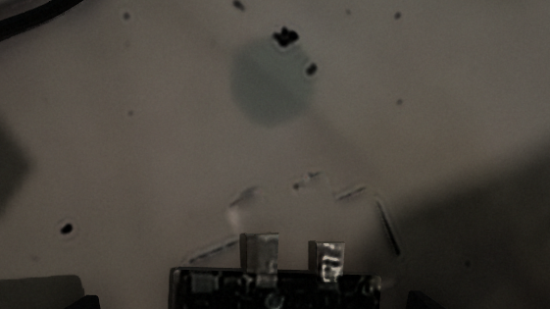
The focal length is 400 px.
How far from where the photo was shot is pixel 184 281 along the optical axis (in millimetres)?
123

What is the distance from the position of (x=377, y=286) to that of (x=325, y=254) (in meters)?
0.02

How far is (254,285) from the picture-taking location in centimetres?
12.3

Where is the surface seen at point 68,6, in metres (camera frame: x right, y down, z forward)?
(-0.062, -0.044, 0.121)

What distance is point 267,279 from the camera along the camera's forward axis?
123 mm

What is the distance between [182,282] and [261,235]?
0.092ft

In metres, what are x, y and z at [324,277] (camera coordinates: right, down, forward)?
(0.015, 0.037, 0.123)

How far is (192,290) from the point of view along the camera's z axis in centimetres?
12.3

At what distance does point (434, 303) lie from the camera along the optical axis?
0.317 ft

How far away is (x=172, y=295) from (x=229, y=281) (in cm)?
1.8

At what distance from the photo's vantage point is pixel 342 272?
12.3cm

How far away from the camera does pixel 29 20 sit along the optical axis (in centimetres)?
11.9

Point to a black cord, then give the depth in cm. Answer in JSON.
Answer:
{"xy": [46, 13], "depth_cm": 12.0}

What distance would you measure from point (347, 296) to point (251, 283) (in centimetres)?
3.0

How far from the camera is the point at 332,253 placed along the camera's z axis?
12.3cm
